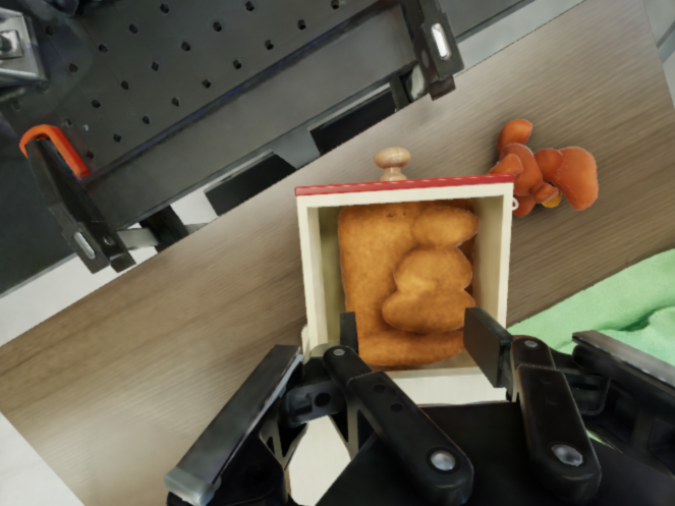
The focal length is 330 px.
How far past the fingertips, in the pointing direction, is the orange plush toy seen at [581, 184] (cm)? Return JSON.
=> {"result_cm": 8.2}
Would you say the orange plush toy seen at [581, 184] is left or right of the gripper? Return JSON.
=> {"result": "right"}
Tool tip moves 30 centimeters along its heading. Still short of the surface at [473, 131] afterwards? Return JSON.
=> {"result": false}
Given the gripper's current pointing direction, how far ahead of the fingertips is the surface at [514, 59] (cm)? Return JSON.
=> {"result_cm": 13.2}
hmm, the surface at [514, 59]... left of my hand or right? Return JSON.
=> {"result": "right"}
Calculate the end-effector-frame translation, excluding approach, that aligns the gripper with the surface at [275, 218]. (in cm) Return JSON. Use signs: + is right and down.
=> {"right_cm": -8.7, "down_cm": -3.7}
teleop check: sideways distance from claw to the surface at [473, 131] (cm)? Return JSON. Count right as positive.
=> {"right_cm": 6.9}
